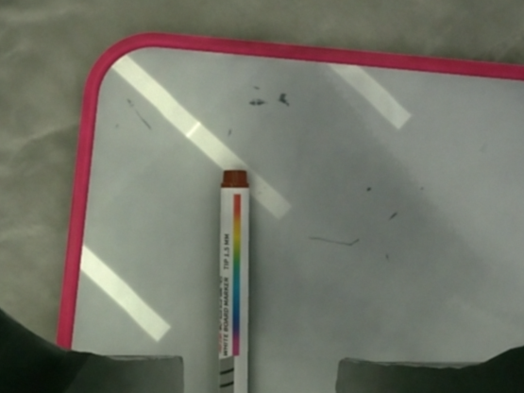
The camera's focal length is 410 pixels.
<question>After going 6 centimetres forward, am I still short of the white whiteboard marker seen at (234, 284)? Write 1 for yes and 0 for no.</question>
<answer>0</answer>
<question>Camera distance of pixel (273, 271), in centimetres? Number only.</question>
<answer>15.6</answer>
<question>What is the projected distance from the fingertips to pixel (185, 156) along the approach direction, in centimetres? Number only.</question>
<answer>6.7</answer>
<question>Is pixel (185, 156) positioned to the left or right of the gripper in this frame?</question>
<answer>left</answer>
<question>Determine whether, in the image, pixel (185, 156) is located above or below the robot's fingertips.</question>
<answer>above</answer>
